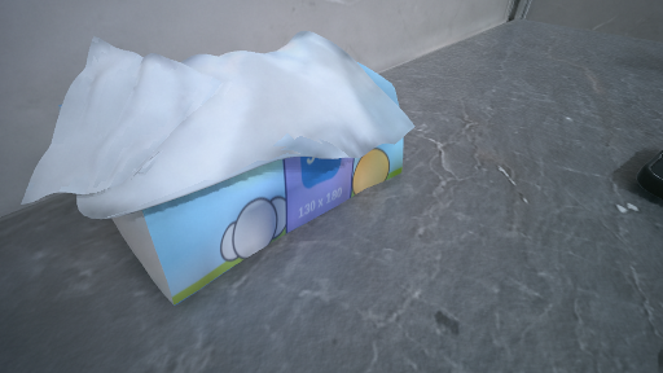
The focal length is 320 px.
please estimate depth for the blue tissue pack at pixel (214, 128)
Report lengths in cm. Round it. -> It's about 10cm away.
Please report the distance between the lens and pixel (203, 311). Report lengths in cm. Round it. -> It's roughly 12cm from the lens.
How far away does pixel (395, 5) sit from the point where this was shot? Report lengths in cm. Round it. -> It's 34cm away.
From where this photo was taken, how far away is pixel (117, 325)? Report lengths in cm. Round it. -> That's 11cm.
